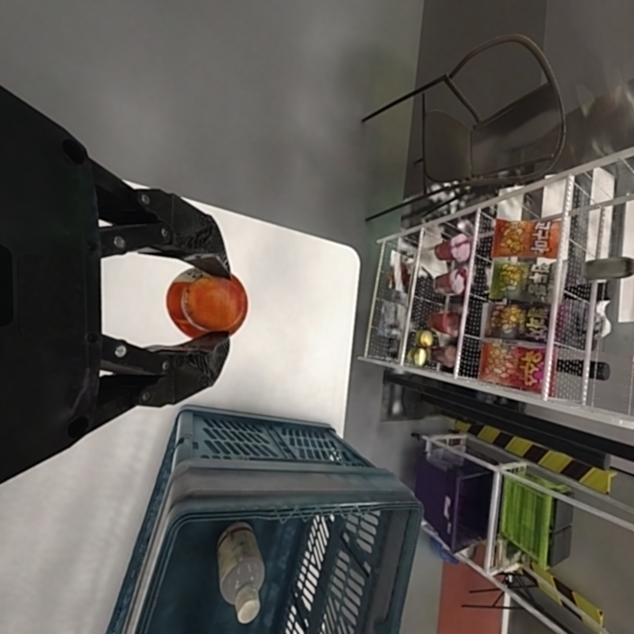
The estimated depth of the dark teal basket seen at (174, 556) from the camera is 17.1 in.
The depth of pixel (123, 246) is 3.7 in.
Seen from the camera, the dark purple snack bag seen at (533, 319) lies at a depth of 37.8 in.
The red pink snack bag seen at (529, 367) has a depth from the camera of 37.0 in.
